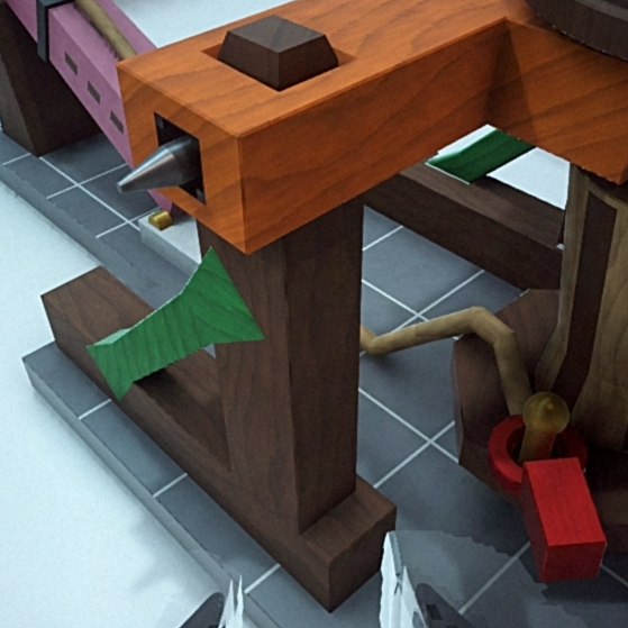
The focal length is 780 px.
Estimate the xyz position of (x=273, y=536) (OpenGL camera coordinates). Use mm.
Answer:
(-8, -44, -152)

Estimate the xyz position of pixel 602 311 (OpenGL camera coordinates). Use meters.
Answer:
(0.047, 0.000, -0.127)

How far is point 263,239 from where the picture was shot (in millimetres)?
94

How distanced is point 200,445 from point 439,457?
56 millimetres

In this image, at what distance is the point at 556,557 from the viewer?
0.388ft

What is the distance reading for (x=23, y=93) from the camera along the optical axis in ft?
0.904

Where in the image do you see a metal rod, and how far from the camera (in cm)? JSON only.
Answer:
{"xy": [179, 155], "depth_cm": 9.2}

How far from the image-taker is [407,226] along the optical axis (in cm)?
24.7

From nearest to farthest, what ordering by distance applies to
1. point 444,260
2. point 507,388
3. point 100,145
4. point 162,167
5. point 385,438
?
point 162,167 < point 507,388 < point 385,438 < point 444,260 < point 100,145

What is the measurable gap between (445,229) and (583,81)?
133 millimetres

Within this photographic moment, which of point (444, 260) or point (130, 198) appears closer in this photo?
point (444, 260)

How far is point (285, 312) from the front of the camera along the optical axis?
0.352 ft

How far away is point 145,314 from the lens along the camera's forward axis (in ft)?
0.626

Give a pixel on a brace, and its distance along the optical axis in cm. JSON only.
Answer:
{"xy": [478, 158], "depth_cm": 22.7}

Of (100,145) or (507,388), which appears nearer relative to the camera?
(507,388)

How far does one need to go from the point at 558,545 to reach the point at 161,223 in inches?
6.18

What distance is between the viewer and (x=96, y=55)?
23.4 cm

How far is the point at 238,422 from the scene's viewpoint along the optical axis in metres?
0.138

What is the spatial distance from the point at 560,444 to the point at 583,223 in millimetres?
41
